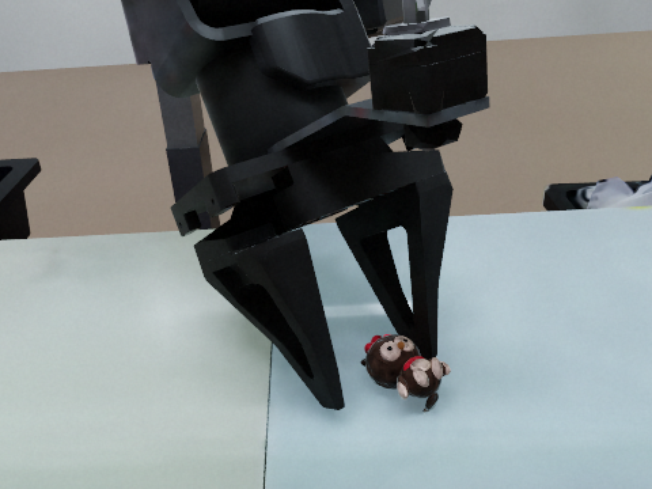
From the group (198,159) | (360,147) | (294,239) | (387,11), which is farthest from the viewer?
(198,159)

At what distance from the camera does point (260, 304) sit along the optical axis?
0.261m

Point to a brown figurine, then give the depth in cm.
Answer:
[390, 359], 25.6 cm

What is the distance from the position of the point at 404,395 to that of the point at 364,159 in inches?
3.69

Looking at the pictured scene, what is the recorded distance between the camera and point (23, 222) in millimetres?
991

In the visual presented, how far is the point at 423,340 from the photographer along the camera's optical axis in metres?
0.271

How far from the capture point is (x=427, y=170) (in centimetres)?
25.2

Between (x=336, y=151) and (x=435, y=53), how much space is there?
0.236 ft

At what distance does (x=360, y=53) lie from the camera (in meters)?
0.251

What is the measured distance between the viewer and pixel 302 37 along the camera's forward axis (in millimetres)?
231

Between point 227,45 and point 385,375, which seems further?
point 385,375

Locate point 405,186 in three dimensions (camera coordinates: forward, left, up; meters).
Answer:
(0.253, -0.032, 0.023)

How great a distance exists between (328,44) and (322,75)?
0.015m

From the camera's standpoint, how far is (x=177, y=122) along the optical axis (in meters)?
0.887

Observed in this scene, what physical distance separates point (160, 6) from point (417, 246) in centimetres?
13.9

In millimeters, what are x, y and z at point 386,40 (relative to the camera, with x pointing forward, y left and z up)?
(175, -17, 57)

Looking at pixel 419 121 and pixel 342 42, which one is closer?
pixel 419 121

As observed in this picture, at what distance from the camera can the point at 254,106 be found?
23.5 centimetres
